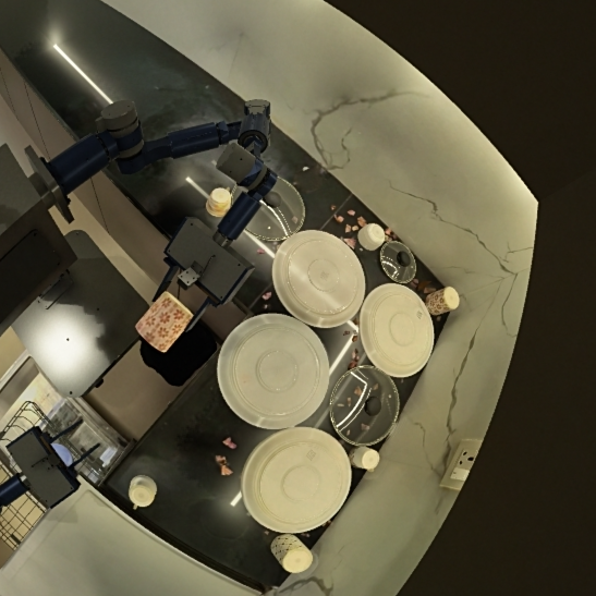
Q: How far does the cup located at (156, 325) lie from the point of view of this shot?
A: 56.5 cm.
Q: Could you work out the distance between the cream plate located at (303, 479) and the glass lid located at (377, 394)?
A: 31.8 cm.
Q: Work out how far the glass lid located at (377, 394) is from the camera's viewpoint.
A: 88.6 cm.
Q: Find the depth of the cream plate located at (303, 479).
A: 75.4 cm.
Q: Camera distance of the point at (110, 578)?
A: 51.5 cm.
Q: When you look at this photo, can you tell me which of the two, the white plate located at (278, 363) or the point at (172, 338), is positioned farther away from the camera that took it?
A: The white plate located at (278, 363).
